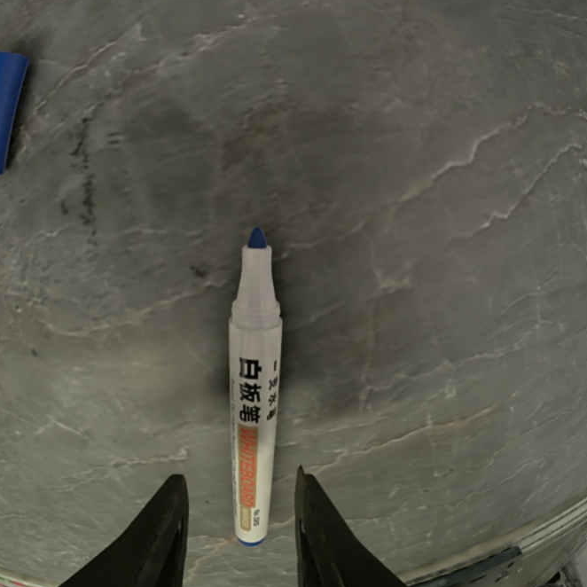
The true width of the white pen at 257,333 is 0.013m.
